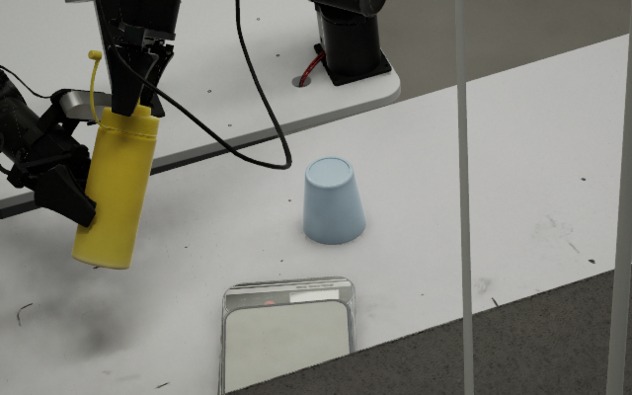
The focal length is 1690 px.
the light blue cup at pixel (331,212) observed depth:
1.92 meters
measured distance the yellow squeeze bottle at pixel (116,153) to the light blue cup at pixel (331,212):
0.29 meters
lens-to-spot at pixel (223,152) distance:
2.33 meters
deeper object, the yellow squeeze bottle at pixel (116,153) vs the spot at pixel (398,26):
The spot at pixel (398,26)
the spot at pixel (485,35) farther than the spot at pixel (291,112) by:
1.35 meters
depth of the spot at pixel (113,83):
1.72 meters
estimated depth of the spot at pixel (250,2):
2.35 meters
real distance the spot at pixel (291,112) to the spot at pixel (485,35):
1.43 meters
